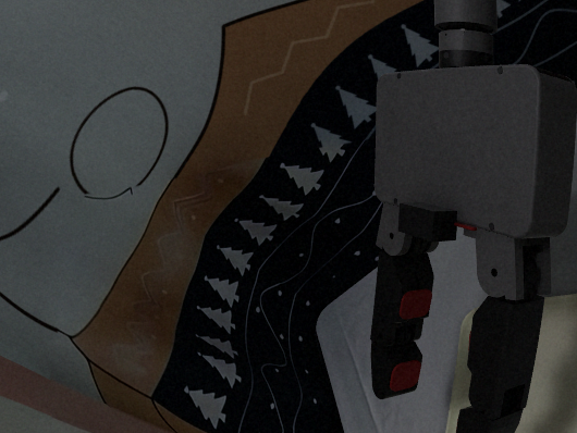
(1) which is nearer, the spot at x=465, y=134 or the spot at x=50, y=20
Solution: spot at x=465, y=134
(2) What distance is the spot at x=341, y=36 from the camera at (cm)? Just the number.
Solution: 66.2
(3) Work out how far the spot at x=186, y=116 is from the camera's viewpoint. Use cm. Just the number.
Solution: 69.5
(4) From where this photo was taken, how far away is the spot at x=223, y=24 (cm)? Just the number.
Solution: 63.7
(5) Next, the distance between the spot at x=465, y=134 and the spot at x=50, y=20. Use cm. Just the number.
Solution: 52.1
